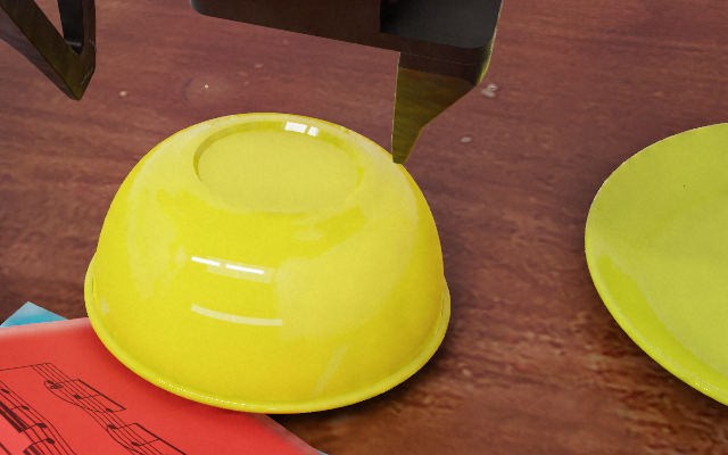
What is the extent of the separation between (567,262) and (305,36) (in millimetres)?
173

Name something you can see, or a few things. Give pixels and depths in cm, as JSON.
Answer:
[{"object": "yellow green bowl", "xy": [273, 225], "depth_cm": 36.8}]

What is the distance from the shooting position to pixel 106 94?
1.708 ft

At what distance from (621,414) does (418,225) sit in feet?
0.270

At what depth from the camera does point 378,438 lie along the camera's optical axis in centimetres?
38.2

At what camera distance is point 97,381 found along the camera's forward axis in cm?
37.1

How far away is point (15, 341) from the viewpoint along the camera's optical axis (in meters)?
0.374

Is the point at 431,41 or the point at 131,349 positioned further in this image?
the point at 131,349

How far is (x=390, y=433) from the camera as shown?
1.256ft

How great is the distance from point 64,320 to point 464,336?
0.127 m

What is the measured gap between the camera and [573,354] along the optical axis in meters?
0.409

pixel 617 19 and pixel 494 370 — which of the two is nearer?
pixel 494 370

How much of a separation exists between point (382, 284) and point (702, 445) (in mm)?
104

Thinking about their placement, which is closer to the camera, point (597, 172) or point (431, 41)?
point (431, 41)

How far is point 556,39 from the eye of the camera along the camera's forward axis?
55.6 centimetres

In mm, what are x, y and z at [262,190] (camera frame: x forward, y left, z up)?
(384, 30, 11)

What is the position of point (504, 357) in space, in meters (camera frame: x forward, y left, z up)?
(0.408, -0.044, -0.040)

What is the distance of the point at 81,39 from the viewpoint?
1.236ft
